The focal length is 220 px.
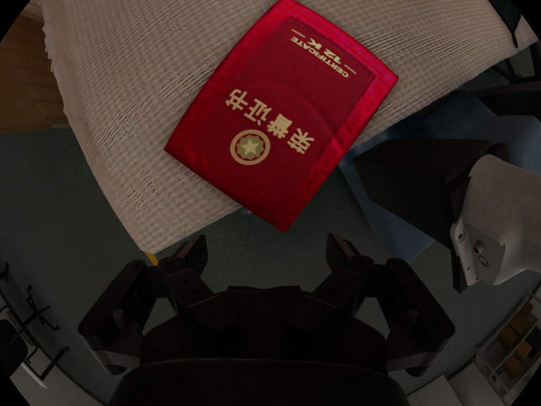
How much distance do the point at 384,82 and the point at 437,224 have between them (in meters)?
0.256

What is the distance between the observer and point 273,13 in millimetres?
167

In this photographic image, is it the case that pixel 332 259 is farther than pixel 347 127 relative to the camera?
No

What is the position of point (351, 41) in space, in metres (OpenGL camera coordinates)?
(0.086, 0.171, -0.175)

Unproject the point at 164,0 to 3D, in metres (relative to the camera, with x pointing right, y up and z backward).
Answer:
(-0.135, 0.259, -0.165)

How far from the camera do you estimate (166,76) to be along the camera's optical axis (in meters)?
0.195

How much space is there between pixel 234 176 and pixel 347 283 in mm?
162

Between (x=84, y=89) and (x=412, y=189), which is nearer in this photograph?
(x=84, y=89)

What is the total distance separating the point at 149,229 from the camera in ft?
0.787

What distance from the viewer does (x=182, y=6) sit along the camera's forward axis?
0.171 m

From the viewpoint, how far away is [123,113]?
0.204 meters

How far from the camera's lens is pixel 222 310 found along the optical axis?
60 millimetres

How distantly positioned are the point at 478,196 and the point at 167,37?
43.1 cm

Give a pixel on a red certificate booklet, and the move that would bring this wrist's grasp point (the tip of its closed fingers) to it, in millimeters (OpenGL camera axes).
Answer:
(237, 130), offset (-30, 100, -47)

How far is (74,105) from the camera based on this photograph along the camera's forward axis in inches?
7.72

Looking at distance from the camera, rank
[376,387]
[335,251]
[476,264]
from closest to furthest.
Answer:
[376,387] → [335,251] → [476,264]

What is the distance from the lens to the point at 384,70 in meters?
0.182

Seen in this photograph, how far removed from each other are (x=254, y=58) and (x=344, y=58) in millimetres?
92
